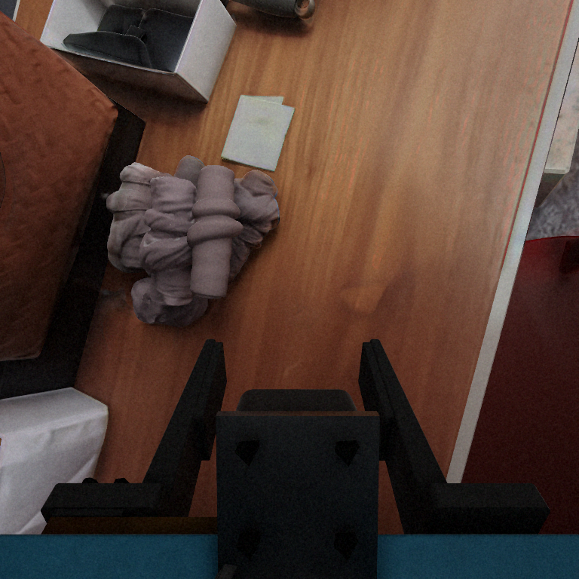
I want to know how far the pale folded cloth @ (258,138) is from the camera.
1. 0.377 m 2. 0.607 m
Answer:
1
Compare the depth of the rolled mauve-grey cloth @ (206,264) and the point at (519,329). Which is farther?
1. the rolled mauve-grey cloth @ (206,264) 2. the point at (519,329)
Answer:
2
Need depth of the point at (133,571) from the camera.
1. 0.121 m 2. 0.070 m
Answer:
2
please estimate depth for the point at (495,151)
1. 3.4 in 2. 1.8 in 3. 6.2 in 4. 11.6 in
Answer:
4
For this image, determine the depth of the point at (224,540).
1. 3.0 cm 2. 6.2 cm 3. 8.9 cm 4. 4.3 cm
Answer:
2
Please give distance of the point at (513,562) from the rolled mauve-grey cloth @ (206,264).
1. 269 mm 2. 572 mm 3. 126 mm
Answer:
1
